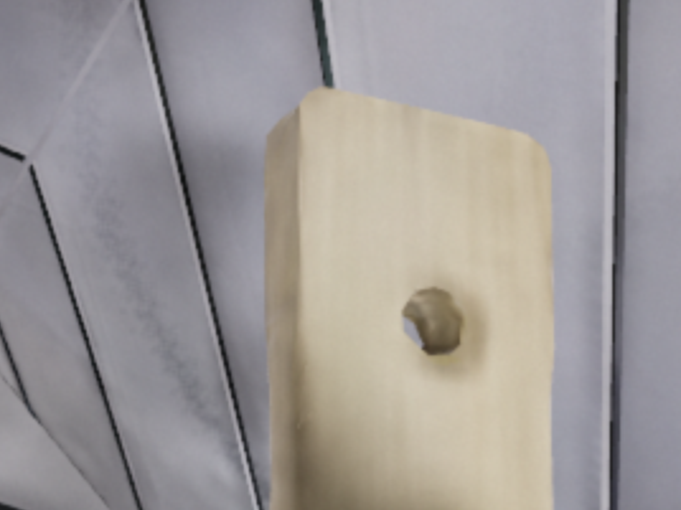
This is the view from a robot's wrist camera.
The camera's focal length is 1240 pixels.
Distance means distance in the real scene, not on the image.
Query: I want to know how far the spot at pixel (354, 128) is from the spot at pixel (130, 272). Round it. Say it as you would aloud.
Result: Twenty-one centimetres.
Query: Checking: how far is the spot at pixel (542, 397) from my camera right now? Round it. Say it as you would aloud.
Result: Ten centimetres.
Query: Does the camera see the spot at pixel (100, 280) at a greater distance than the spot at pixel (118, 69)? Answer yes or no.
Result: Yes.
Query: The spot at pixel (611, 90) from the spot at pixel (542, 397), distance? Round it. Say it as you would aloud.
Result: Nine centimetres.
